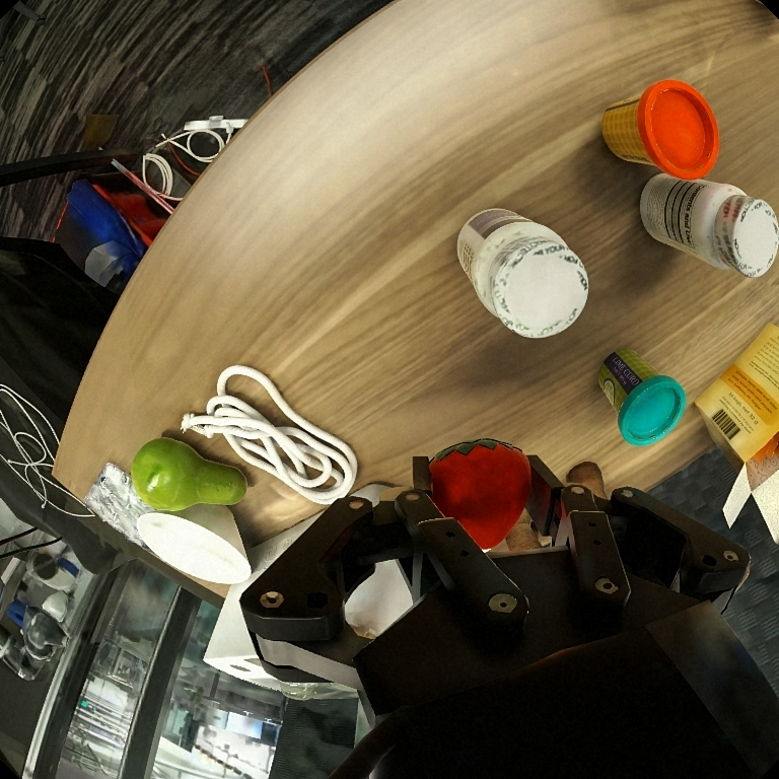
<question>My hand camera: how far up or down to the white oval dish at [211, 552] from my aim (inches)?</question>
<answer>7 inches down.</answer>
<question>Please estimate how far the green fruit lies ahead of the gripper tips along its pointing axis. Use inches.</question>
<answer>3 inches.</answer>
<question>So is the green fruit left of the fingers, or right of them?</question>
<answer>Left.</answer>
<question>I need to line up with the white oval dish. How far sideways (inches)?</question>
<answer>9 inches to the left.</answer>
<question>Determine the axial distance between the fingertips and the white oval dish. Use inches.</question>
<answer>6 inches.</answer>
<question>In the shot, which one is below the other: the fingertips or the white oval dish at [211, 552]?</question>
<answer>The white oval dish at [211, 552].</answer>
